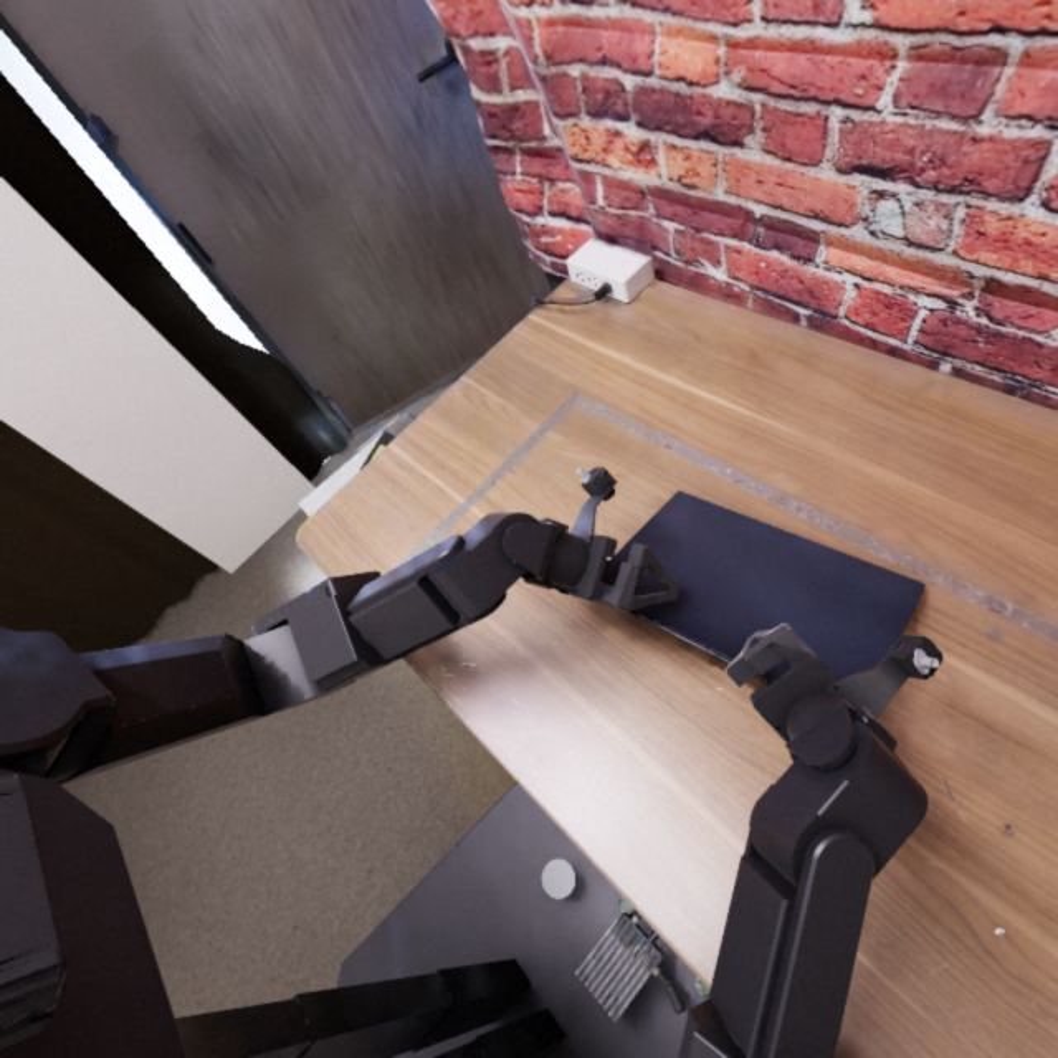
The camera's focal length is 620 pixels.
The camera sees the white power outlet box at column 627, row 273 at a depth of 102.4 centimeters.
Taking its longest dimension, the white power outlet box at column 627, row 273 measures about 14.8 centimeters.
